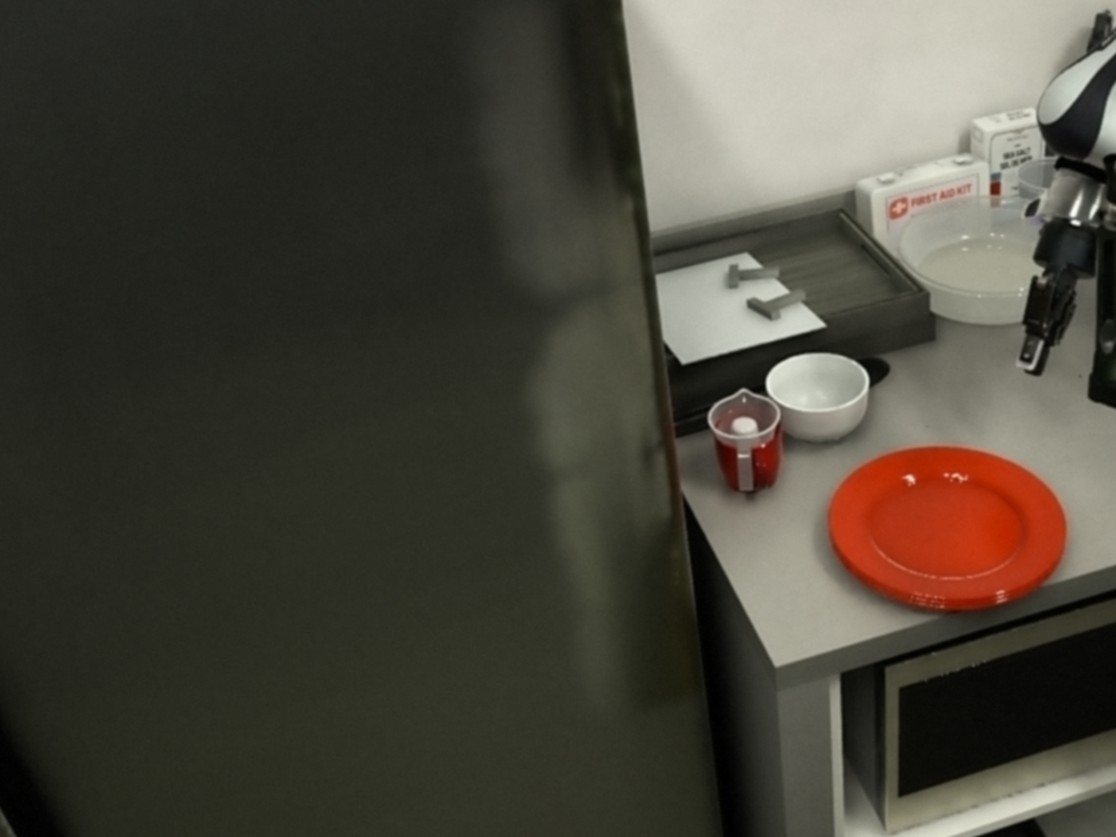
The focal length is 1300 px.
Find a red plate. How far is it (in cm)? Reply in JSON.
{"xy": [1010, 519], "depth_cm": 147.9}
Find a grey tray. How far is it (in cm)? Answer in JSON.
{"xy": [881, 321], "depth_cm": 177.7}
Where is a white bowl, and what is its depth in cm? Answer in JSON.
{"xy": [816, 414], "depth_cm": 159.3}
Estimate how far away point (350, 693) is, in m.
1.276
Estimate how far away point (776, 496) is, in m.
1.584
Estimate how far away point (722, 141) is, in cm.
194.0
